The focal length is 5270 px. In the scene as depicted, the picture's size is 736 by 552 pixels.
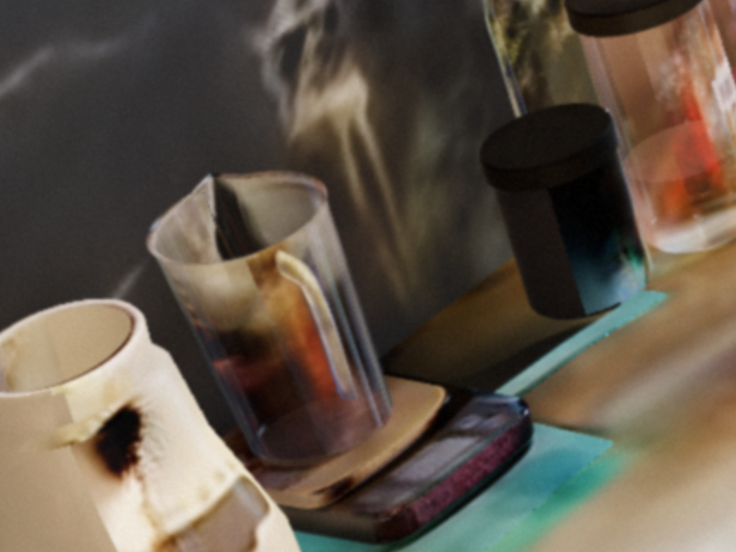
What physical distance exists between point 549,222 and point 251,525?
1.169ft

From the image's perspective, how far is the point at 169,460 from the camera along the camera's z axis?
10.082 ft

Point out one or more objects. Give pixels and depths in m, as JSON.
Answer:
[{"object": "cream-white container", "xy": [95, 513], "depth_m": 3.055}, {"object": "teal cloth", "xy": [571, 456], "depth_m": 3.203}, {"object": "clear measuring jug", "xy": [294, 294], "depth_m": 3.172}, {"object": "black jar", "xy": [551, 234], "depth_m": 3.344}]

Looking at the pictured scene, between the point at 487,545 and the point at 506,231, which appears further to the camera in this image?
the point at 506,231

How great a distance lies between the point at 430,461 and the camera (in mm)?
3206

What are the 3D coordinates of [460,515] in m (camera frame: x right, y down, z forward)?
(0.055, 0.144, 3.179)

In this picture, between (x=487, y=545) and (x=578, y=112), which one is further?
(x=578, y=112)

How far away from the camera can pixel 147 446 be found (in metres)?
3.06

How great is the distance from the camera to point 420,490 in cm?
317.6

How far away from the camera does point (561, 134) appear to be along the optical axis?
131.91 inches

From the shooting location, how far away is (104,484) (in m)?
3.05

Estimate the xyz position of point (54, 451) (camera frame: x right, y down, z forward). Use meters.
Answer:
(-0.181, 0.101, 3.050)

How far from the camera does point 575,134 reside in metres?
3.34

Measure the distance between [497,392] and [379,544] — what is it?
0.590ft

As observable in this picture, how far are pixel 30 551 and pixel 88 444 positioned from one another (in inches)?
3.32

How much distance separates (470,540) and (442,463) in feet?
0.23

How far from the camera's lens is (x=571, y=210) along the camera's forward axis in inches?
131.30
